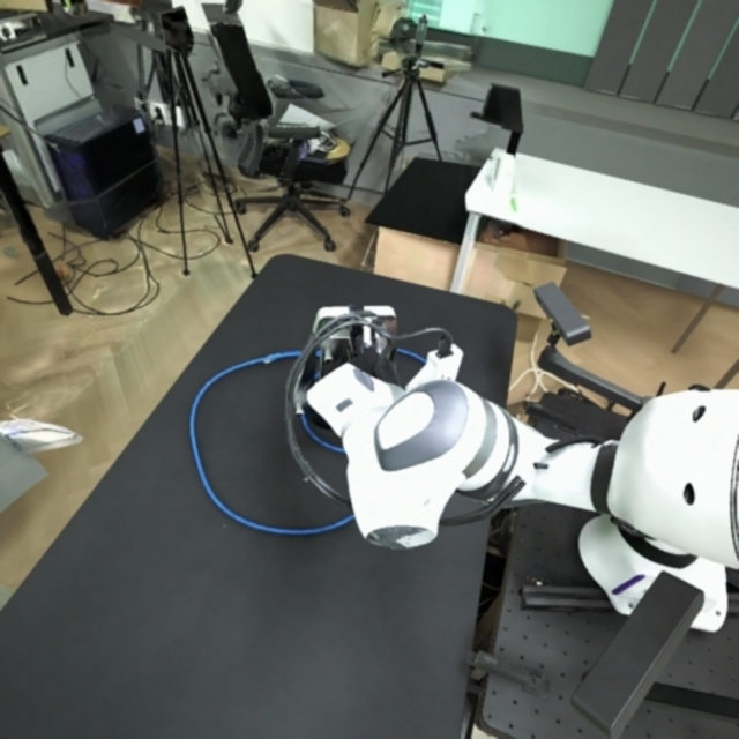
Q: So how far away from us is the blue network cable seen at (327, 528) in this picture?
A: About 874 mm from the camera.
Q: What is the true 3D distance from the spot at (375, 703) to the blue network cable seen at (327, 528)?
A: Roughly 268 mm.
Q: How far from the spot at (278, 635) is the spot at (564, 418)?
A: The distance is about 672 mm.
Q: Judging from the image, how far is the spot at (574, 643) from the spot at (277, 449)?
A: Roughly 596 mm.
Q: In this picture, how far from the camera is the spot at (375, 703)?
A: Its depth is about 710 mm.
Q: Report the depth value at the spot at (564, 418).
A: Around 1035 mm.
